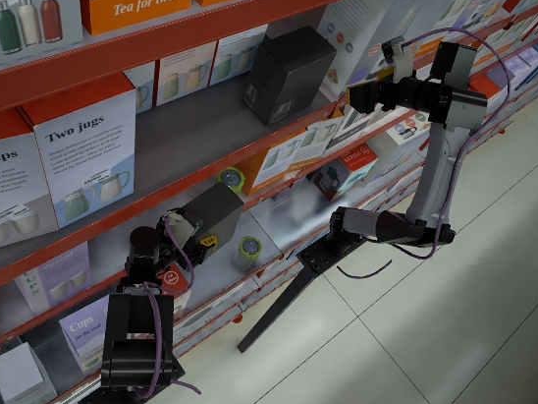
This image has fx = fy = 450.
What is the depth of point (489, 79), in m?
2.092
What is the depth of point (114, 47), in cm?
50.5
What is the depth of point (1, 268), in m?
0.722
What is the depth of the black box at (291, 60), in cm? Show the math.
Actual size ≈ 22.3 cm
Opposite edges: (261, 122), (309, 25)
Apparent size = √((309 − 261)² + (122 − 25)²) = 108 px
Distance from the camera = focal length × actual size / apparent size = 450 × 22.3 / 108 = 92.9 cm
